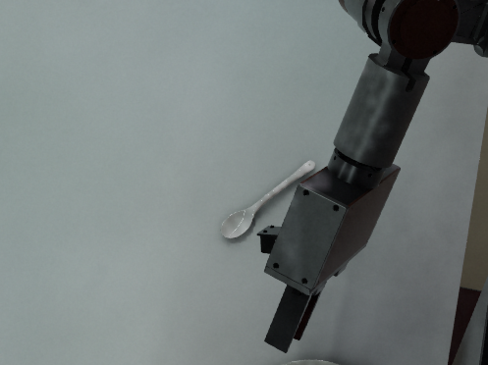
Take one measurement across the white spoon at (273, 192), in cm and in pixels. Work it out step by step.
Actual span ≈ 12.4 cm
Opposite edges: (223, 236), (311, 160)
Apparent span = √((311 − 223)² + (236 − 160)²) = 116 px
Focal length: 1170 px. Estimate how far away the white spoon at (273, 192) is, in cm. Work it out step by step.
Depth = focal length × actual span ÷ apparent span = 1170 × 12.4 ÷ 116 = 125.1 cm
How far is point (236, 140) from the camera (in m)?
1.210
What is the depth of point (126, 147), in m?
1.214
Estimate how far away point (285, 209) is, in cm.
117.0
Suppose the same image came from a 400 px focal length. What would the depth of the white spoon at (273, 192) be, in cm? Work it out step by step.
Depth = focal length × actual span ÷ apparent span = 400 × 12.4 ÷ 116 = 42.8 cm
